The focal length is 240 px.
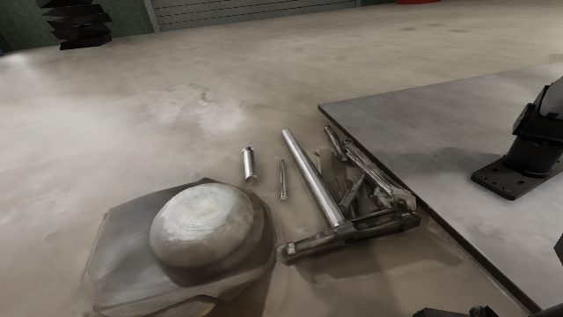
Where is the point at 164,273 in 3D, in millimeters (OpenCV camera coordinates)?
(-161, 159, 330)

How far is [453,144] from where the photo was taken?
0.53 meters

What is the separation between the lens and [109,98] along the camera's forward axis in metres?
1.08

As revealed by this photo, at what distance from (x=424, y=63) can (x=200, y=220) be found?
117.0cm

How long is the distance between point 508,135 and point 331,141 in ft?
1.30

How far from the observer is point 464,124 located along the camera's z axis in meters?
0.60

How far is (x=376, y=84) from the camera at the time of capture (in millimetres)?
915

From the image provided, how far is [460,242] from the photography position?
0.35 meters

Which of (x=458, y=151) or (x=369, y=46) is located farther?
(x=369, y=46)

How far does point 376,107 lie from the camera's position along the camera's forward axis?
71.7 cm

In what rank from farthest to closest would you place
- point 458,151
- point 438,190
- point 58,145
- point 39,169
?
point 58,145, point 39,169, point 458,151, point 438,190

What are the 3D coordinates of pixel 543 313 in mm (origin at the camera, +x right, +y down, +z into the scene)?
(162, 96, 148)

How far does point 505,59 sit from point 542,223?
3.357 ft

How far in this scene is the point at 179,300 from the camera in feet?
0.99

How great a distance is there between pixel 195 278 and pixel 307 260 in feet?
0.52

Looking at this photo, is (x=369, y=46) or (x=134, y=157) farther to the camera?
(x=369, y=46)

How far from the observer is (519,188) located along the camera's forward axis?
15.48 inches
